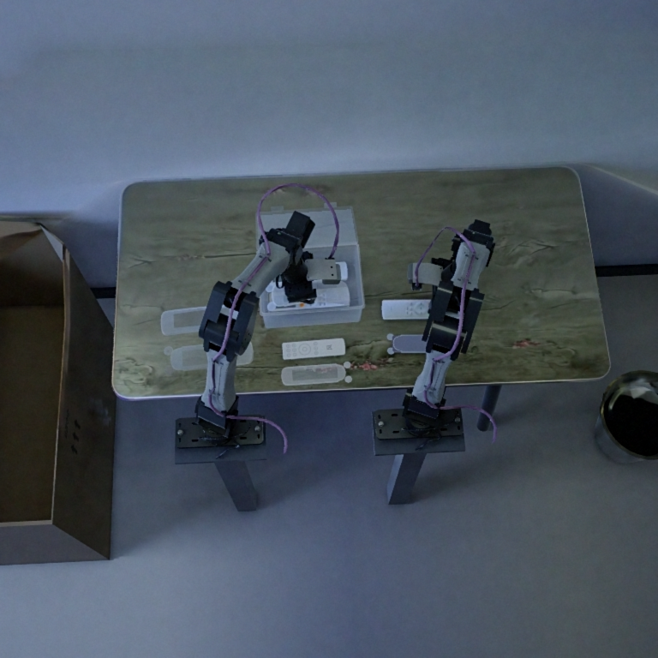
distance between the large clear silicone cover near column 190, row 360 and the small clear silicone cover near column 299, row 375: 0.9 ft
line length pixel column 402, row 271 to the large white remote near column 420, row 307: 0.4 ft
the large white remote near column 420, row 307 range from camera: 7.4 ft
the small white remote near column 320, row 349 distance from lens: 7.3 ft
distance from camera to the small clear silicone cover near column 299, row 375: 7.2 ft
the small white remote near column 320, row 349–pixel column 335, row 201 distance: 1.4 ft
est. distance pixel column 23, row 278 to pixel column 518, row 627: 6.0 ft
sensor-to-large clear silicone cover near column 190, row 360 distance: 7.3 ft
